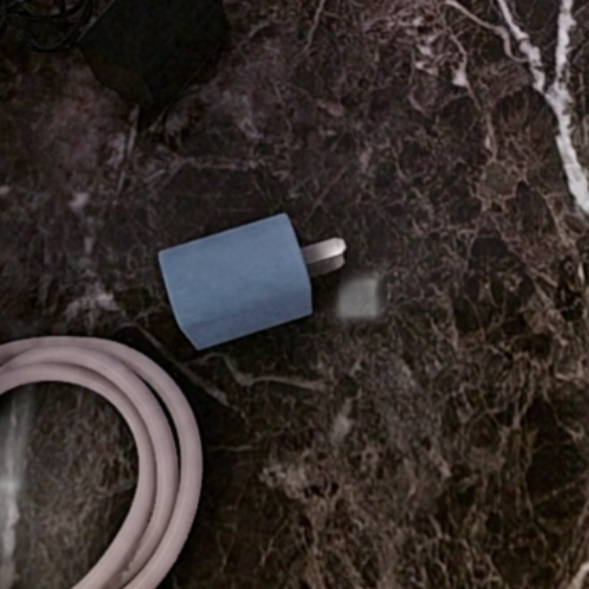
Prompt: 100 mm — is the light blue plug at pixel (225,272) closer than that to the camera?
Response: No.

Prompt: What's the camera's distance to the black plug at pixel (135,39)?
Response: Approximately 238 mm.

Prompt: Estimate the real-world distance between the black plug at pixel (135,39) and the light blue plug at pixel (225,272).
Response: Approximately 110 mm.

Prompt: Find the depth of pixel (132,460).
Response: Approximately 215 mm.

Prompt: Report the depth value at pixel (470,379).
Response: Approximately 219 mm.

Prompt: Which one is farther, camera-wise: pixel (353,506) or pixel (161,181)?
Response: Pixel (161,181).

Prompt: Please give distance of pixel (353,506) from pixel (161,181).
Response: Approximately 142 mm.

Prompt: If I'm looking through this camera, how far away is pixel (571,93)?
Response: Approximately 255 mm.

